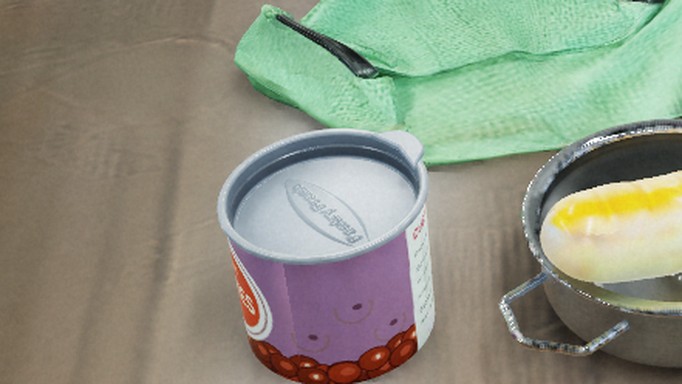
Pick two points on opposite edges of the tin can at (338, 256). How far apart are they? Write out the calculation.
True size ≈ 6.1 cm
Edge pixels: (232, 262), (429, 252)
Size in the image = sqrt((429 - 232)^2 + (262 - 252)^2) = 197 px
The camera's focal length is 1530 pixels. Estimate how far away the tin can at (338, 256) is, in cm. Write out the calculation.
Distance from the camera = focal length * true size / size in the image = 1530 * 6.1 / 197 = 47.4 cm
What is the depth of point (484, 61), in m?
0.62
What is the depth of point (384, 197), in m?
0.48
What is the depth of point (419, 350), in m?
0.49
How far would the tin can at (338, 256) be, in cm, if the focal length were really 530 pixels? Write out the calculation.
Distance from the camera = focal length * true size / size in the image = 530 * 6.1 / 197 = 16.4 cm
